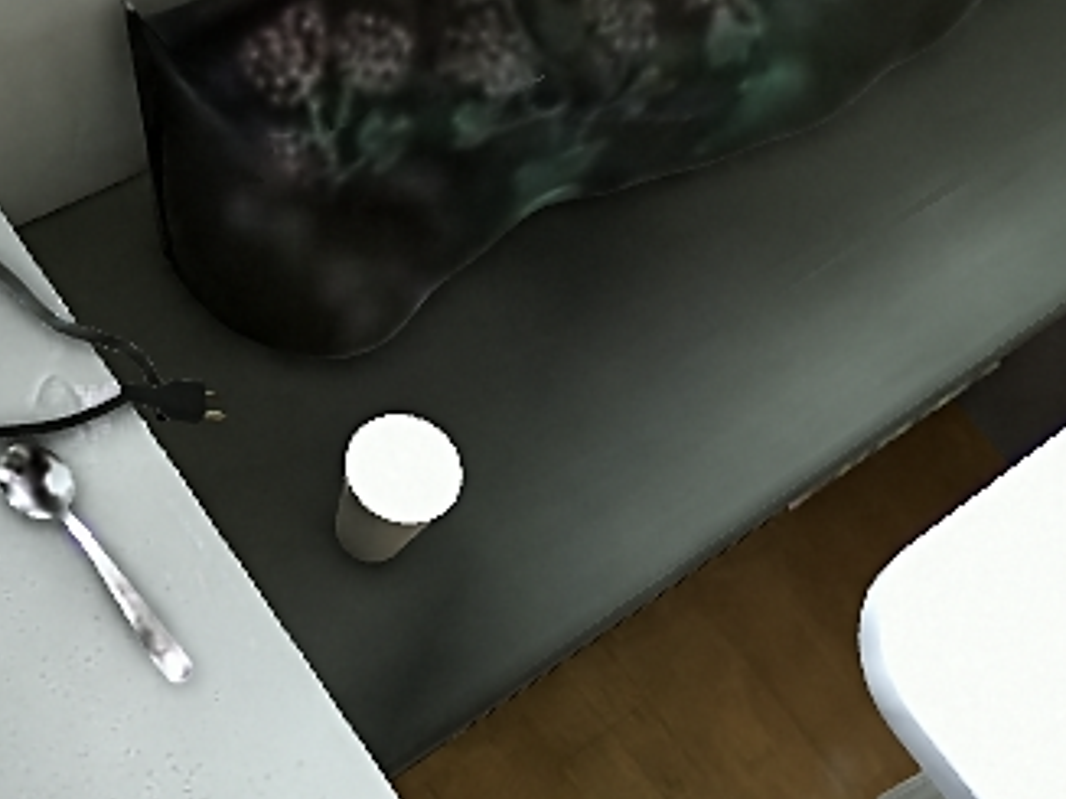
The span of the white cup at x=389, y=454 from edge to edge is 0.09 meters.
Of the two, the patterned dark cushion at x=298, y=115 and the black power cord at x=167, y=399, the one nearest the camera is the black power cord.
